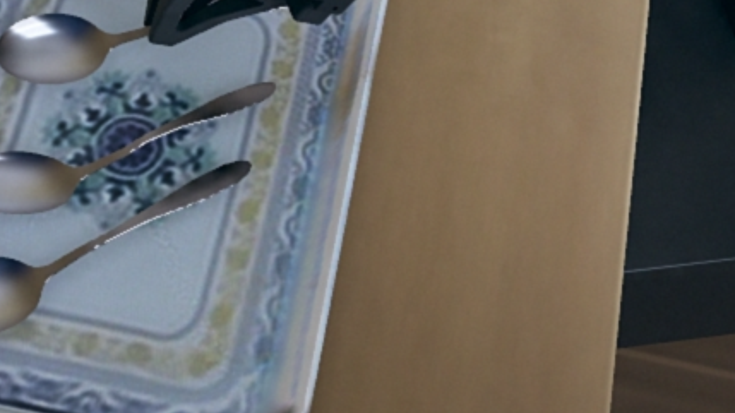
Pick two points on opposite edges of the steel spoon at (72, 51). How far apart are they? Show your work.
True span ≈ 3.4 cm
Edges: (72, 15), (72, 82)
Apparent span = 82 - 15 = 67 px
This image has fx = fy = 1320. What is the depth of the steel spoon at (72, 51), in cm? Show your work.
Depth = focal length × true span / apparent span = 1320 × 3.4 / 67 = 67.0 cm
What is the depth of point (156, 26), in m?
0.632
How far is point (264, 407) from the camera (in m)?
0.584
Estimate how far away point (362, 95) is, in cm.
64.4
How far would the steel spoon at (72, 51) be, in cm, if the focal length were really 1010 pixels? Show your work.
Depth = focal length × true span / apparent span = 1010 × 3.4 / 67 = 51.3 cm
